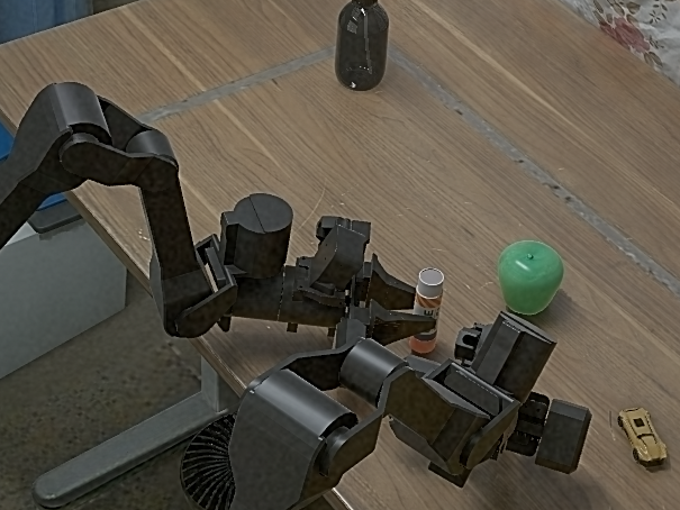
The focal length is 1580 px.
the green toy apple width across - 0.2 feet
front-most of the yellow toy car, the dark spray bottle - the yellow toy car
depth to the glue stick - 5.2 feet
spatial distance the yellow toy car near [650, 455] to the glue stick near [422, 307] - 0.9 feet
